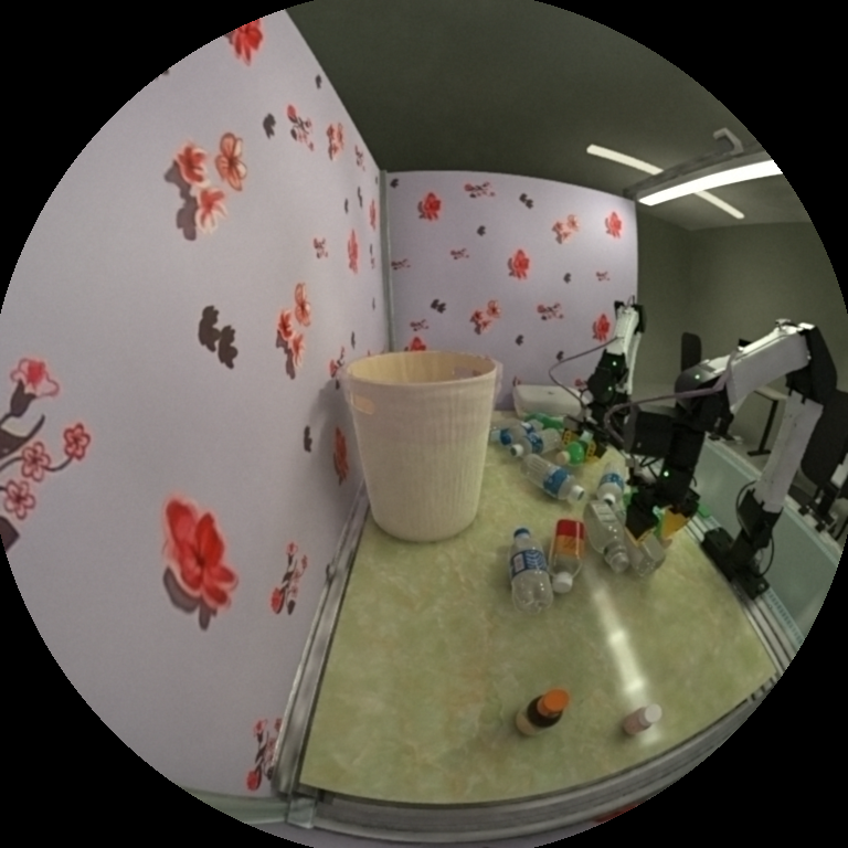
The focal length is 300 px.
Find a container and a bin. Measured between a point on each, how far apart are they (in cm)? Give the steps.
Container: pixel (387, 383), depth: about 39.0 cm
Bin: pixel (427, 501), depth: about 47.7 cm
Offset in the image plane: about 18.7 cm
Depth offset = 47.7 - 39.0 = 8.7 cm
Distance = sqrt(offset in the image plane^2 + depth offset^2) = sqrt(18.7^2 + 8.7^2) = 20.6 cm
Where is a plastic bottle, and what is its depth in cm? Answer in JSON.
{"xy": [569, 563], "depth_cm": 39.6}
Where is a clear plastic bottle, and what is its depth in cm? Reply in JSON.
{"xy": [528, 446], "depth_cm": 75.3}
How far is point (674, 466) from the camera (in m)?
0.327
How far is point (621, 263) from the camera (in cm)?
92.9
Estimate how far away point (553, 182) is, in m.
0.827
